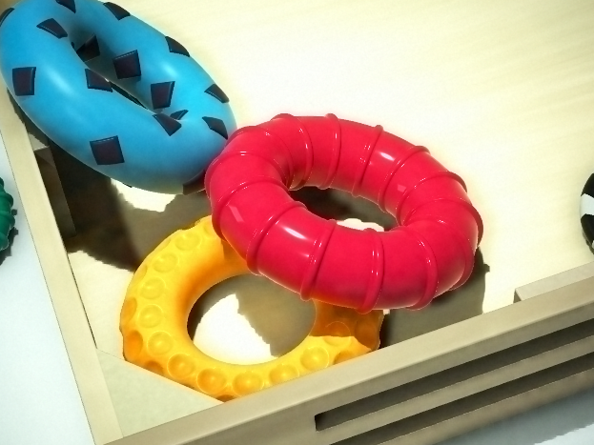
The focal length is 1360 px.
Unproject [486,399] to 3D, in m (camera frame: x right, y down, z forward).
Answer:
(0.060, 0.056, 0.432)

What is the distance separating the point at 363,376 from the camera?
0.394 metres

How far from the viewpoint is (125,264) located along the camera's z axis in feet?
1.600

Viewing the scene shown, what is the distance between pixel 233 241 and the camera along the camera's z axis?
0.435 meters

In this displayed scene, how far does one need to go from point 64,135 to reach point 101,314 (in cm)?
6.7

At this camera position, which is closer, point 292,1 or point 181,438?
point 181,438

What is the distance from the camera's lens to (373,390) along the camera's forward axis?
39.9 cm

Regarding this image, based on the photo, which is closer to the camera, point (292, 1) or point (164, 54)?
point (164, 54)

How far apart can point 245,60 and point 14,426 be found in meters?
0.179

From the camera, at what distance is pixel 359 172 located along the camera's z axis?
47.7cm

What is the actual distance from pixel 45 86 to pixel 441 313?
0.154 m

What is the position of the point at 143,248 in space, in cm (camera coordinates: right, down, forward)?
(-5.6, 0.9, 49.2)

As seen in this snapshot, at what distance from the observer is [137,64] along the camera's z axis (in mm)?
507

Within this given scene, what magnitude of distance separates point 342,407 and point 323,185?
10.1 centimetres

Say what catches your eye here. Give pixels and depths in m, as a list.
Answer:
- big red ring [378, 173]: 0.476 m
- big blue ring [69, 63]: 0.449 m

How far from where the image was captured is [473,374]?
414mm

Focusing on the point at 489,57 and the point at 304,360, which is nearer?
the point at 304,360

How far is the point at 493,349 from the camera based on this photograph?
1.330 feet
